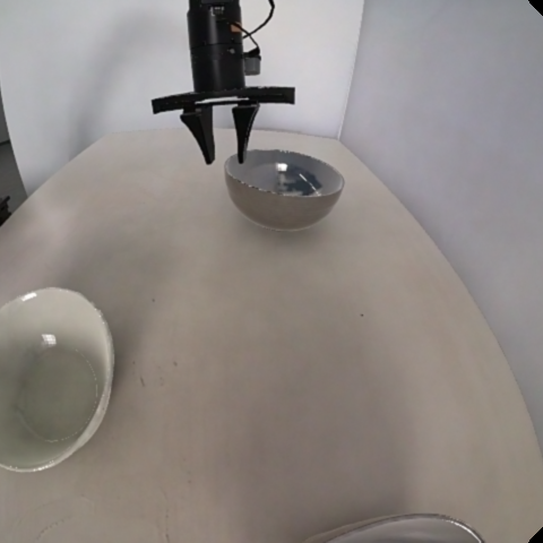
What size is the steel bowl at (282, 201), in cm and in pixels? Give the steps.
Physical size ~ 12.3 cm
Edge pixels: (227, 190), (342, 190)
Apparent size = 342 - 227 = 115 px
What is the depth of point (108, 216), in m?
0.315
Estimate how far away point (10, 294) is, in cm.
20.4
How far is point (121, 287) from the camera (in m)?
0.231
